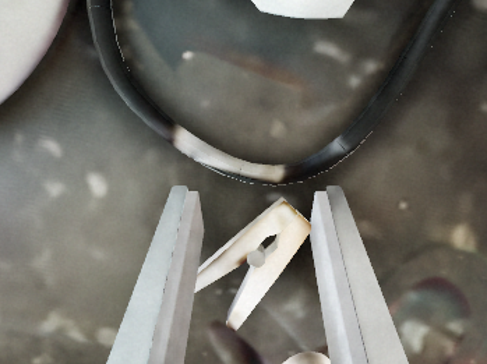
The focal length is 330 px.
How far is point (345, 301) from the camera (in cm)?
6.7
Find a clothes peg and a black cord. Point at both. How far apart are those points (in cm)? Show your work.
Clothes peg: at (267, 222), depth ≈ 9.8 cm
Black cord: at (422, 48), depth ≈ 10.3 cm
Offset in the image plane ≈ 7.3 cm
Depth offset = 10.3 - 9.8 = 0.5 cm
Distance = sqrt(offset in the image plane^2 + depth offset^2) = sqrt(7.3^2 + 0.5^2) = 7.3 cm
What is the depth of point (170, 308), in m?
0.066
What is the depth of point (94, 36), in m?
0.102
